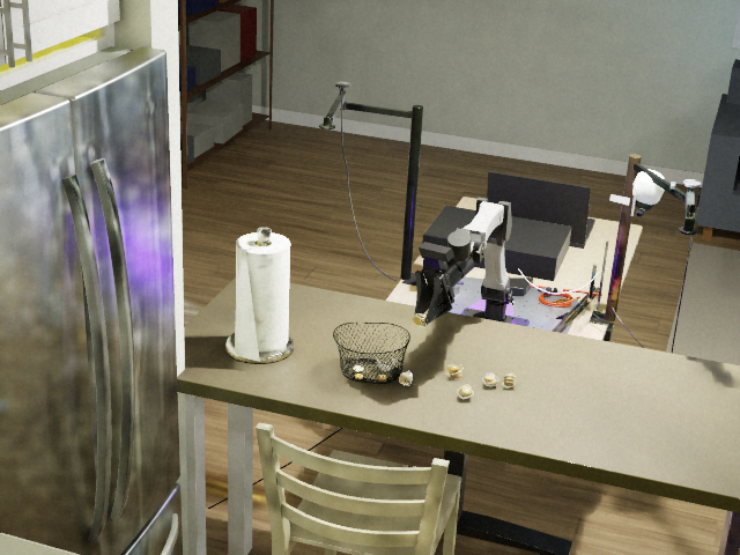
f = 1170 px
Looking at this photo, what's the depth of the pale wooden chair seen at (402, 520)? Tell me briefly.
I'd say 2.97 m.
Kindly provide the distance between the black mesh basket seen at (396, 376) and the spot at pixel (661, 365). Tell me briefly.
roughly 0.73 m
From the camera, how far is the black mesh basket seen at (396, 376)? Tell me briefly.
Roughly 3.03 m from the viewpoint.
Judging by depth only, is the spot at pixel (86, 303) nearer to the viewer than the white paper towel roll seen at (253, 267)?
Yes
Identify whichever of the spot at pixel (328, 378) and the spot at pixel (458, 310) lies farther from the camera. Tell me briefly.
It's the spot at pixel (458, 310).
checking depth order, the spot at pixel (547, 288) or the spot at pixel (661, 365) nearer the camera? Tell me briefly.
The spot at pixel (661, 365) sits closer.
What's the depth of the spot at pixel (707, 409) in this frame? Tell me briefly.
2.96 m or so.
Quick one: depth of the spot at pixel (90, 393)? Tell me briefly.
Approximately 2.43 m.
